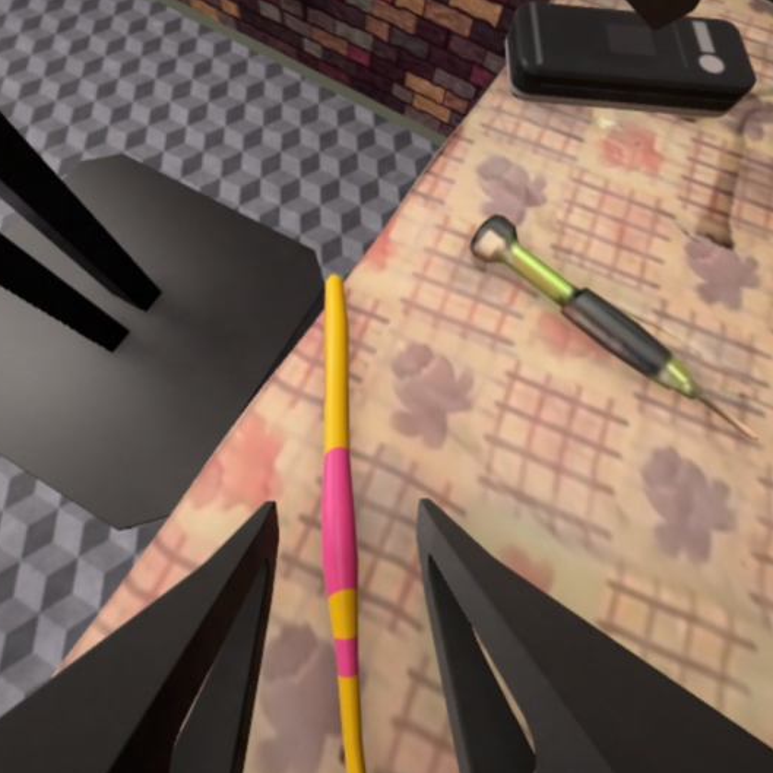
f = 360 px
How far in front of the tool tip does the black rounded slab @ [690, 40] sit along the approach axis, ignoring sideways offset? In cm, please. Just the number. 15.3
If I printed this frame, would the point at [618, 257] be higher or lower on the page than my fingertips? higher
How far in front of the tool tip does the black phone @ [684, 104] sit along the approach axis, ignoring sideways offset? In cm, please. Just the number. 14.2
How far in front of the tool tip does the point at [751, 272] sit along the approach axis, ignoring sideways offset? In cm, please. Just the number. 8.4
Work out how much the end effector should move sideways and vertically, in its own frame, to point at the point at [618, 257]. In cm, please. right 12.5 and up 6.4
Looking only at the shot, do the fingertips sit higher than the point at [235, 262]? no
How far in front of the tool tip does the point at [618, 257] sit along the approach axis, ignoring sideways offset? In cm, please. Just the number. 8.8
